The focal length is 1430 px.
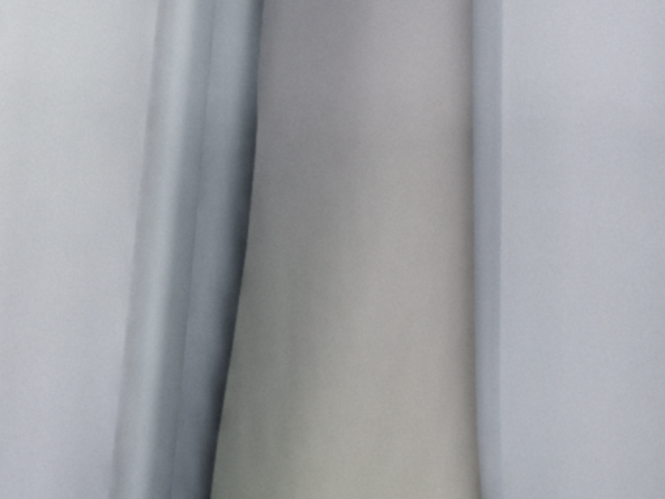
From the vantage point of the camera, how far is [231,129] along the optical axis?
0.127 m

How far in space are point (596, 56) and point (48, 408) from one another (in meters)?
0.045

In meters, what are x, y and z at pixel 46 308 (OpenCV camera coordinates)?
(-0.019, 0.004, 0.096)

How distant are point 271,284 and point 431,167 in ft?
0.055

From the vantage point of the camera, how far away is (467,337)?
10.4 centimetres

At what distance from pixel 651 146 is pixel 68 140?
4.0 cm

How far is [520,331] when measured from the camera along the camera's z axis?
0.098 metres

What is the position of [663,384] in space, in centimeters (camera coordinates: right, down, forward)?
(2.2, 0.9, 9.8)

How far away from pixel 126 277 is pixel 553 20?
3.5cm

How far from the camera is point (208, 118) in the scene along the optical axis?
126mm

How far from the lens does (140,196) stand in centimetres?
9.9

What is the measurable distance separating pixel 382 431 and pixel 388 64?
0.029 meters

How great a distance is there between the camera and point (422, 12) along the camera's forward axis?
0.113 metres

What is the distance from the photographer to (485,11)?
107 millimetres

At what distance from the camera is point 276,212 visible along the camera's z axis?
4.65 inches

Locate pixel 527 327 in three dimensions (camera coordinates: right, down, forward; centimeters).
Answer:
(1.3, 0.5, 9.8)

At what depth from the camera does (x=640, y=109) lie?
10.2cm
